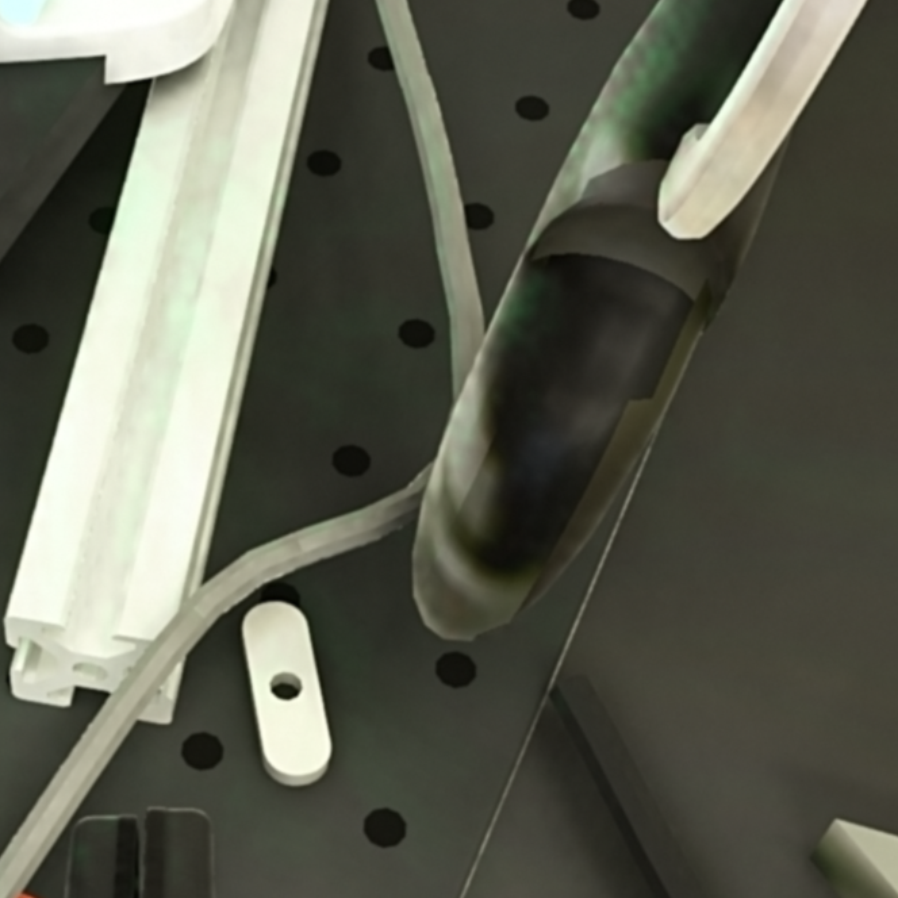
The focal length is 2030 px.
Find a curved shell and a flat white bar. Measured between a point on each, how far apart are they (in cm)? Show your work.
Curved shell: pixel (763, 0), depth ≈ 18.3 cm
Flat white bar: pixel (281, 736), depth ≈ 25.8 cm
Difference in the image plane ≈ 8.2 cm
Depth difference = 25.8 − 18.3 = 7.5 cm
Straight-line distance = √(difference in the image plane² + depth difference²) = √(8.2² + 7.5²) = 11.1 cm
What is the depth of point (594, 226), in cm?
19.8
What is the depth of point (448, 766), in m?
0.26
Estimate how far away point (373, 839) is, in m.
0.26
